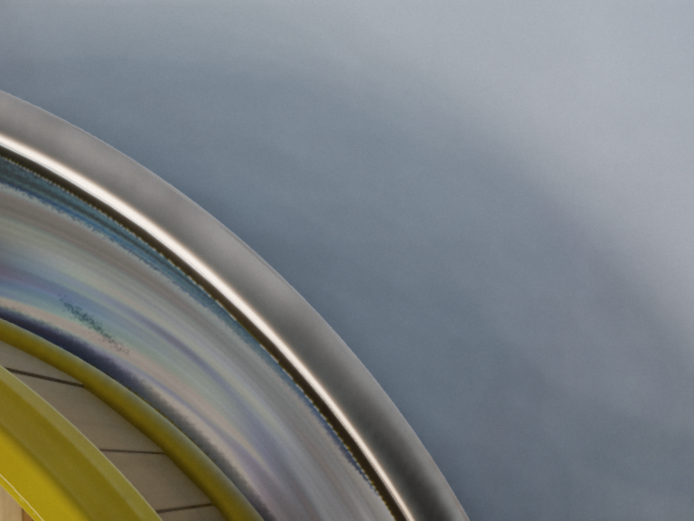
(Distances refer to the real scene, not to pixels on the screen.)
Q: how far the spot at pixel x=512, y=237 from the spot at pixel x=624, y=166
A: The distance is about 0.026 m.
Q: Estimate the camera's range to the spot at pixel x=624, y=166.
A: Maybe 0.218 m.
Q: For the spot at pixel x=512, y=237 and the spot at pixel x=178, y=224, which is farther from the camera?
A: The spot at pixel x=512, y=237, it's more distant.
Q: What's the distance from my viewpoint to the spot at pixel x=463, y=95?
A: Maybe 0.224 m.
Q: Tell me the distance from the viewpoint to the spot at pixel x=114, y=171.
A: Its depth is about 0.152 m.
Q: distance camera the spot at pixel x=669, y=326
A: Estimated at 0.213 m.
